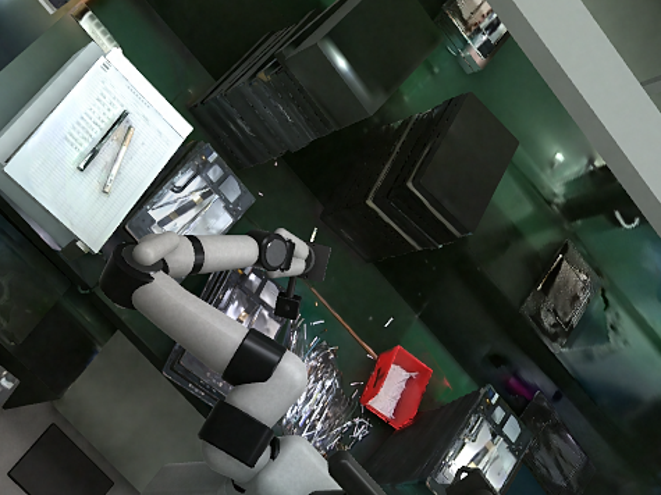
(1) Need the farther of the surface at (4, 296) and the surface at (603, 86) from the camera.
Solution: the surface at (4, 296)
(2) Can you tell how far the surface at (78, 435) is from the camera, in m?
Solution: about 2.70 metres
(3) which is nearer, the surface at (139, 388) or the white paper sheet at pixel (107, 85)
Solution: the white paper sheet at pixel (107, 85)
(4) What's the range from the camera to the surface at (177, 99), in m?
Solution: about 2.36 metres
